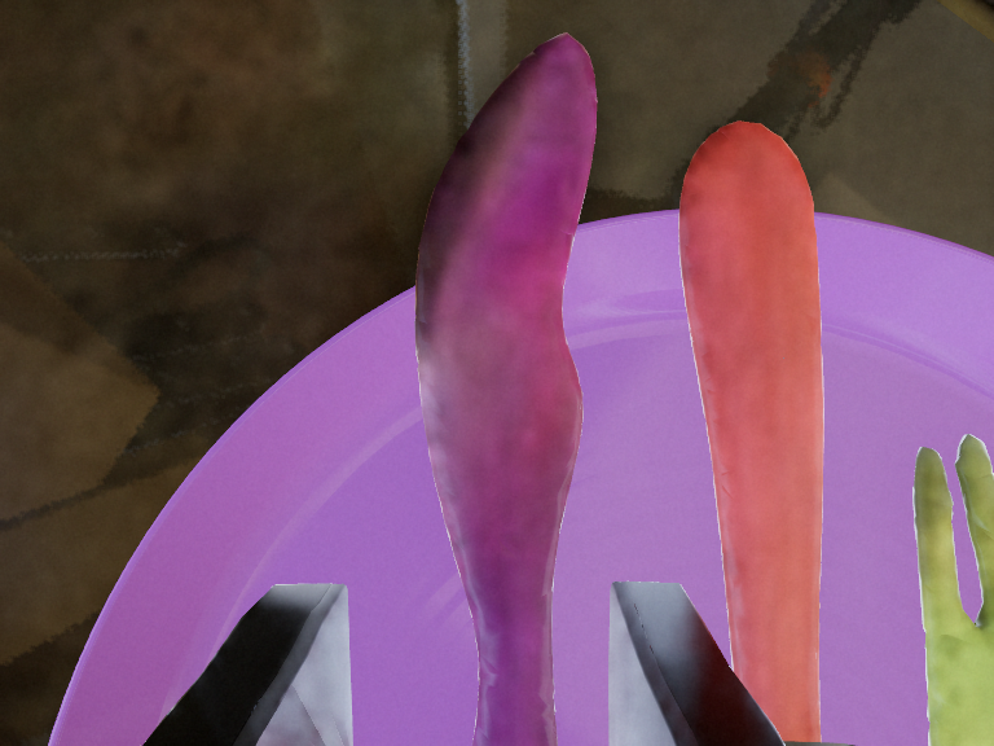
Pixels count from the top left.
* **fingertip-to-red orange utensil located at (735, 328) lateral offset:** 3 centimetres right
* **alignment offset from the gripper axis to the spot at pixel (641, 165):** 3 centimetres right, then 6 centimetres up
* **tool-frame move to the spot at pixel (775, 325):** 4 centimetres right, then 3 centimetres up, then 4 centimetres forward
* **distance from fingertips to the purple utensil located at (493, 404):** 4 centimetres
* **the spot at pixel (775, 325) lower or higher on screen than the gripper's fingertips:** higher
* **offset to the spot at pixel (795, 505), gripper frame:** 4 centimetres right, then 1 centimetre up, then 3 centimetres forward
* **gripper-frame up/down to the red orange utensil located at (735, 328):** 3 centimetres up
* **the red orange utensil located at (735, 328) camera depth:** 12 centimetres
